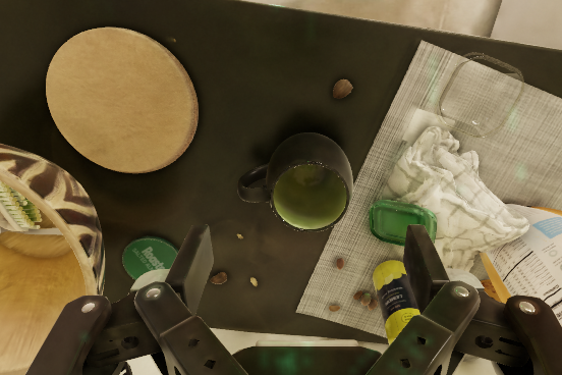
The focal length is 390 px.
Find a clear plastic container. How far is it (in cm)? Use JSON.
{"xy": [469, 109], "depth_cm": 50.3}
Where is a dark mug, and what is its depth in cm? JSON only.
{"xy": [296, 175], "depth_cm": 52.9}
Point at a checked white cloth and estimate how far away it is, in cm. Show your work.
Pixel: (465, 217)
Edge pixels: (405, 149), (495, 248)
Size in pixels = √((495 − 405)² + (248 − 149)²) = 134 px
Real size ≈ 17.6 cm
Depth = focal length × real size / size in pixels = 390 × 17.6 / 134 = 51.2 cm
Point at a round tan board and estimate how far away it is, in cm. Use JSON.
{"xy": [103, 75], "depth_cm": 47.4}
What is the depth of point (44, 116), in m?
0.502
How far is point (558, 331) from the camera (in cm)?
11.4
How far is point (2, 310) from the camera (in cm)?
52.6
